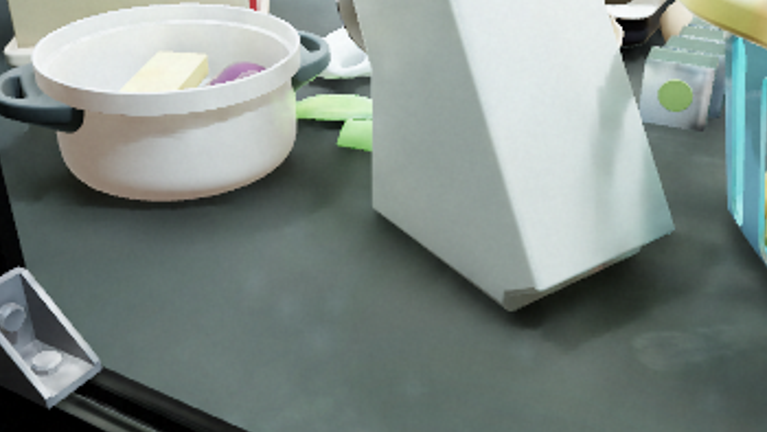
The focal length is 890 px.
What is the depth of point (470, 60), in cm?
30.6
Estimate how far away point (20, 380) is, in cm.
25.2
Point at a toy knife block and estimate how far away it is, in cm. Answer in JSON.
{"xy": [522, 9], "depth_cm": 32.0}
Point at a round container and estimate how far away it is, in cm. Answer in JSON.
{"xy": [147, 141], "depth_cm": 37.0}
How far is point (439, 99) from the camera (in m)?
0.325
